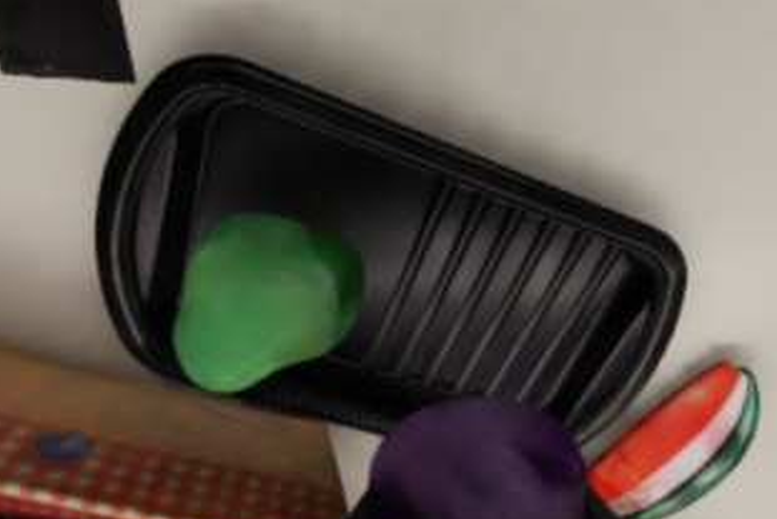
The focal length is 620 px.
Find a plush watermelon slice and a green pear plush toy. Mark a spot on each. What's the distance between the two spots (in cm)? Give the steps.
Plush watermelon slice: pixel (698, 460), depth: about 33.9 cm
Green pear plush toy: pixel (261, 282), depth: about 23.2 cm
Gap across the image: about 22.0 cm
Depth gap = 33.9 - 23.2 = 10.7 cm
Distance = sqrt(gap across the image^2 + depth gap^2) = sqrt(22.0^2 + 10.7^2) = 24.5 cm
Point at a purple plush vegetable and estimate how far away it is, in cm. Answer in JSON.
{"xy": [490, 517], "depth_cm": 17.8}
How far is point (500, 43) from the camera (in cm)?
24.8
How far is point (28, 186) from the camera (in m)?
0.269
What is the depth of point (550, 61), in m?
0.253
